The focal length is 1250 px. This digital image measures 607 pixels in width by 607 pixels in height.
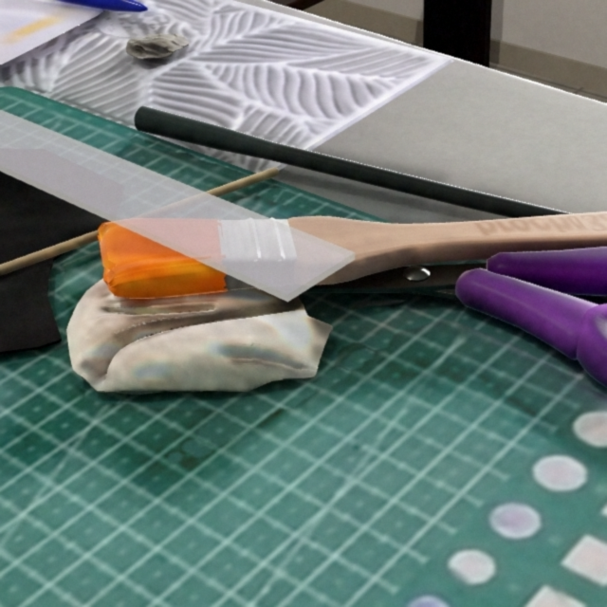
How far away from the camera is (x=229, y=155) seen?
15.92 inches

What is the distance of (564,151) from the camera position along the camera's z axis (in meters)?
0.399

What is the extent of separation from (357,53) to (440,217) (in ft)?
0.406

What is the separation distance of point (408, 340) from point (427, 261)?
0.085 ft

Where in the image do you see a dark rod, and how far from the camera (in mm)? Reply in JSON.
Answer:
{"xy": [146, 114], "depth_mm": 404}

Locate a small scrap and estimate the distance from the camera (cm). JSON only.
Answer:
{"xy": [155, 48], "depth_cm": 46.7}

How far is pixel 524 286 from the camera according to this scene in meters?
0.311

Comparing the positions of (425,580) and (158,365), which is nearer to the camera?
(425,580)

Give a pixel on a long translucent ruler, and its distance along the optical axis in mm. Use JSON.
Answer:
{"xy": [214, 237], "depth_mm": 318}

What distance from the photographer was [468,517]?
260mm

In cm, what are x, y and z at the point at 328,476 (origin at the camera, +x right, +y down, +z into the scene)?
(0.5, 3.8, 27.2)

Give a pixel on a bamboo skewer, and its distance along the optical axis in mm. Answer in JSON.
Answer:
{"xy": [40, 256], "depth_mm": 342}

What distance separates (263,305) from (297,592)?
92mm

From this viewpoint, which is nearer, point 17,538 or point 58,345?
point 17,538

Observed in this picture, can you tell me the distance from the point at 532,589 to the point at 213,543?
65 mm

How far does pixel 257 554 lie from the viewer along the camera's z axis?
0.253 metres

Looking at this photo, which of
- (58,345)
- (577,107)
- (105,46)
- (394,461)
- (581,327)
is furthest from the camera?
(105,46)

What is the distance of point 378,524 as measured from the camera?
0.259 m

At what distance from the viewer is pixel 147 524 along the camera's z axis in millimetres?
262

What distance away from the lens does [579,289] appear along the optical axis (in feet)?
1.035

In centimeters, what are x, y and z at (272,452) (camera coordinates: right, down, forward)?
(-0.7, 3.3, 27.9)
